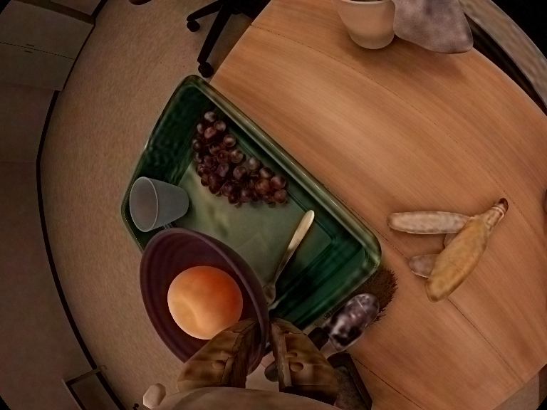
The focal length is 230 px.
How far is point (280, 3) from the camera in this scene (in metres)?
0.28

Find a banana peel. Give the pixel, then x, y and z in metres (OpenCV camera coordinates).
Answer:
(464,238), at (0.197, 0.034, 0.178)

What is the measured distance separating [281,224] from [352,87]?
0.663 feet

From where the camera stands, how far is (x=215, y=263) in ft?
0.76

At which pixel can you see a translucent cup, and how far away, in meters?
[173,200], 0.325 meters

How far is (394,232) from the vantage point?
0.806 ft

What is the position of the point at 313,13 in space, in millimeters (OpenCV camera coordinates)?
(61, -295, 265)

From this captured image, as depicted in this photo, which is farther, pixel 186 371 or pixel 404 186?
pixel 404 186

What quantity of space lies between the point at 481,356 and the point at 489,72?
1.298 ft

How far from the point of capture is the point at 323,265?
0.28 meters

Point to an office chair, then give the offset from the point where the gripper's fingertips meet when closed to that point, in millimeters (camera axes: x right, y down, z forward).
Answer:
[204, 53], offset (-280, -734, 607)

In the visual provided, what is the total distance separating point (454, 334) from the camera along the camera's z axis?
0.21 meters

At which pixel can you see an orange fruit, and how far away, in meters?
[206, 302], 0.172 meters

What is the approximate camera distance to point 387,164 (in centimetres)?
24.5

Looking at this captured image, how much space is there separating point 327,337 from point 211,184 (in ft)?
0.83

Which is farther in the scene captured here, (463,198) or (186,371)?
(463,198)

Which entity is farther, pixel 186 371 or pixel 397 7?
pixel 397 7

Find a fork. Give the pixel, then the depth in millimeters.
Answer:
(300, 233), 285 millimeters

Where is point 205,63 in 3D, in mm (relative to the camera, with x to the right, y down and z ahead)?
(-295, -612, 836)

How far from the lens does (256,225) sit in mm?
317

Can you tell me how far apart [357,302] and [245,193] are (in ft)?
0.61

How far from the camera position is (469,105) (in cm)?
19.1
